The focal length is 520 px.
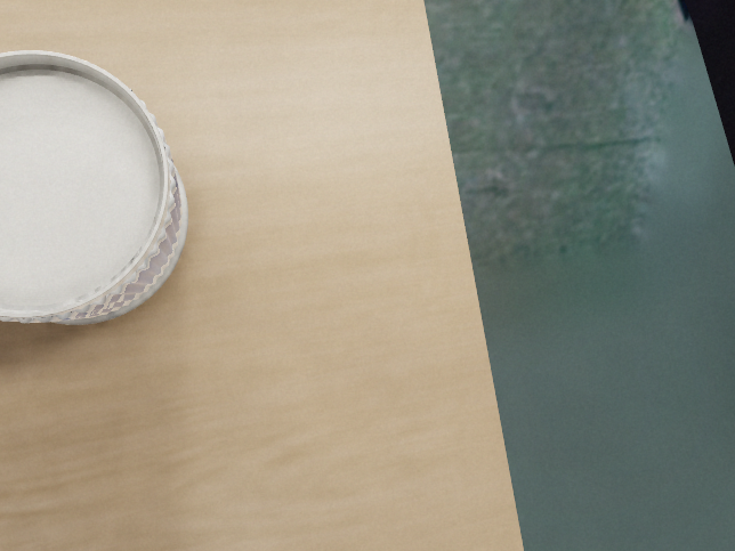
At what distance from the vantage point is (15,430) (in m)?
0.17

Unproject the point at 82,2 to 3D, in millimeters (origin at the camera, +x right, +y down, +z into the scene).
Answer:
(-112, -107, 169)

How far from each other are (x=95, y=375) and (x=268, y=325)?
0.07 metres

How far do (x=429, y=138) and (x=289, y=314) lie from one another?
98 millimetres

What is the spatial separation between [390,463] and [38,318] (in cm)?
16.0

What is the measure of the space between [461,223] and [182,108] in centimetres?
12.9

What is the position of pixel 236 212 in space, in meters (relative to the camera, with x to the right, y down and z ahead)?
(-0.053, -0.025, 0.199)

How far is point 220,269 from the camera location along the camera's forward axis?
197 mm

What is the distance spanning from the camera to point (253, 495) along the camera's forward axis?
20.5 cm

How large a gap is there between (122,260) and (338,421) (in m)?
0.13

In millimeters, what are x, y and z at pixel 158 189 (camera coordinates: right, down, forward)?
(-48, -19, 108)

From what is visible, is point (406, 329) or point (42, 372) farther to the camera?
point (406, 329)

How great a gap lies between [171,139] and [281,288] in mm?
73

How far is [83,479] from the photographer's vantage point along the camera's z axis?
0.18m

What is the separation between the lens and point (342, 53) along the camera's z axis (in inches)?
8.51

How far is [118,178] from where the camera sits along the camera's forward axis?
0.340 ft

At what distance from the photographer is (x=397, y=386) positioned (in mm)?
228

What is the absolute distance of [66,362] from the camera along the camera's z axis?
0.17 metres

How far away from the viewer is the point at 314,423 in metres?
0.21
